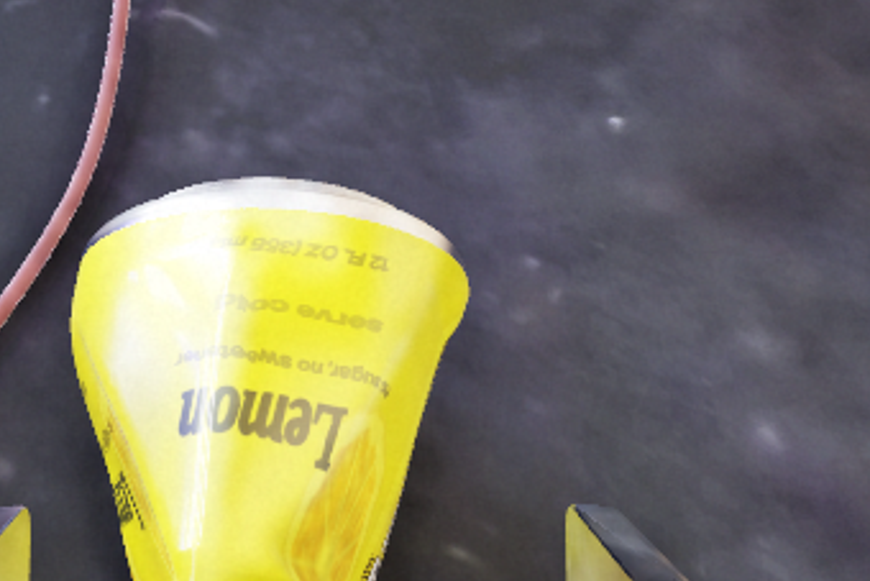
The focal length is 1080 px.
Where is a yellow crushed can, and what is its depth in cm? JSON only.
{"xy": [264, 495], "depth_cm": 13.2}
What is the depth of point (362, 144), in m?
0.25
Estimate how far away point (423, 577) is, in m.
0.20
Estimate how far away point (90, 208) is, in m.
0.23
